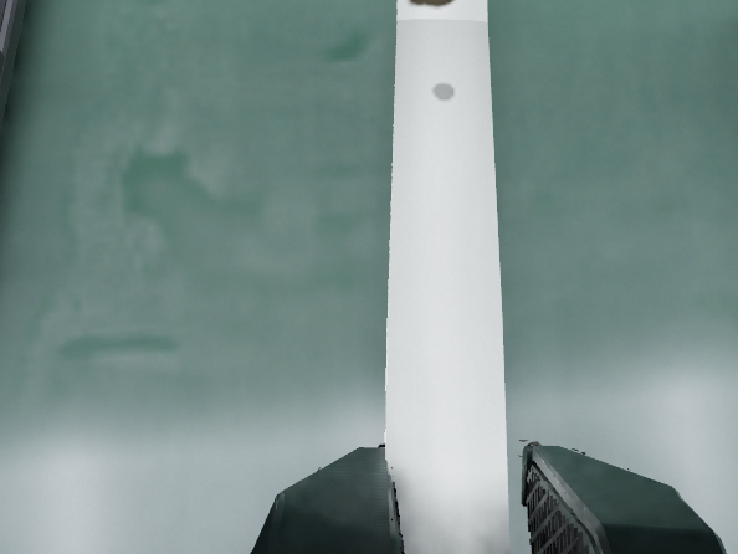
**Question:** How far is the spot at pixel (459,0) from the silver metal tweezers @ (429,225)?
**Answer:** 2.4 centimetres

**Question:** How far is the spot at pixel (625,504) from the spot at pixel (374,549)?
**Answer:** 1.8 centimetres

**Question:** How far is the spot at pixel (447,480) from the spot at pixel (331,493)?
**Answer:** 1.5 centimetres

